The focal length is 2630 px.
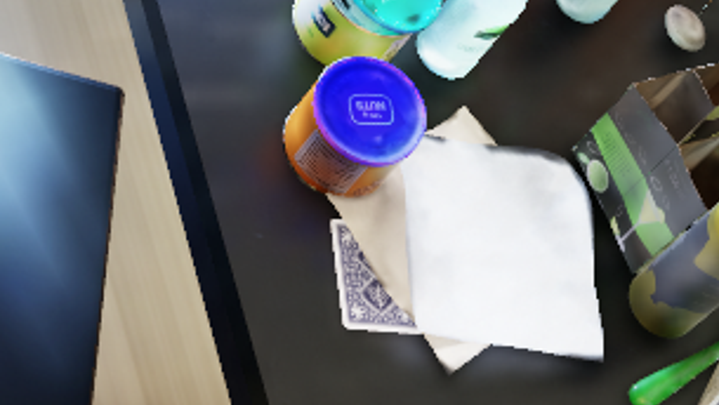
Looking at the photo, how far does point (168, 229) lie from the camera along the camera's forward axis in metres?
2.747

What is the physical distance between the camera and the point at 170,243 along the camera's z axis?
2.740 metres

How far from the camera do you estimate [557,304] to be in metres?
1.953

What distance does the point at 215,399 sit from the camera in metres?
2.675

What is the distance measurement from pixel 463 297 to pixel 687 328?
18.1 cm

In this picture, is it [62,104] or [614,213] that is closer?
[614,213]

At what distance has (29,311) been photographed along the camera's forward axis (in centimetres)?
209.5

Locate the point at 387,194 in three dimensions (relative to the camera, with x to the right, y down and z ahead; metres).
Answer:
(0.021, -0.006, 1.941)

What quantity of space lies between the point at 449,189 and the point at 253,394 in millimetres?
231

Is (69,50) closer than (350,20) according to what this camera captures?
No

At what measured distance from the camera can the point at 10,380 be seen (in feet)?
6.760

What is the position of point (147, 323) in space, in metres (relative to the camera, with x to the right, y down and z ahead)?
(-0.216, 0.124, 2.684)

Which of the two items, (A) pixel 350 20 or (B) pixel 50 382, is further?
(B) pixel 50 382

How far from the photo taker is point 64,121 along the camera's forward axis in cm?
219.1

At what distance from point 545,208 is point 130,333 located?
2.589ft

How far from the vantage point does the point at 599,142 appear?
1.997 metres

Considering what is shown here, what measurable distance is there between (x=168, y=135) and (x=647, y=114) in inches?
14.20
